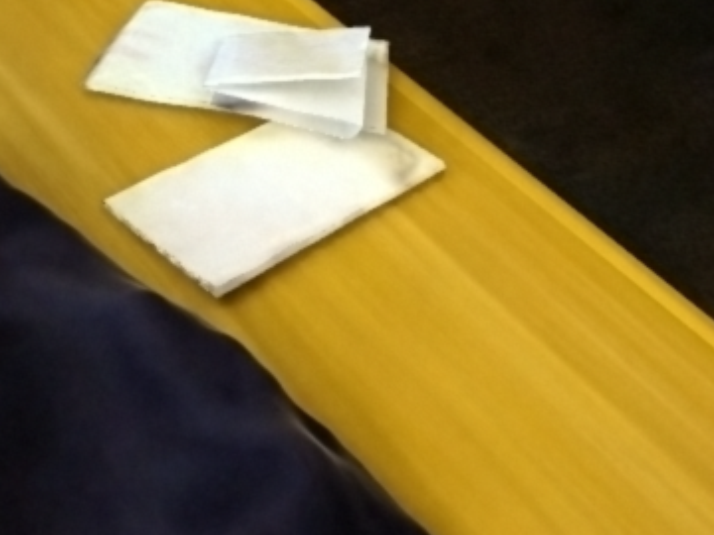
Could you figure out which of pixel (417,464) and the white folded paper at (171,60) is farther away?

The white folded paper at (171,60).

Could you figure out which of pixel (268,468) and pixel (542,434) is farther away?

Pixel (542,434).

Could you figure out which of pixel (2,413) and pixel (121,42) is farther away?

Pixel (121,42).

Could you figure out which of pixel (330,456) and pixel (312,351) is farther away?

Pixel (312,351).

Find the real distance, not the image one, between the white folded paper at (171,60) and pixel (542,434). Give it in millimetres.

Approximately 391 mm.

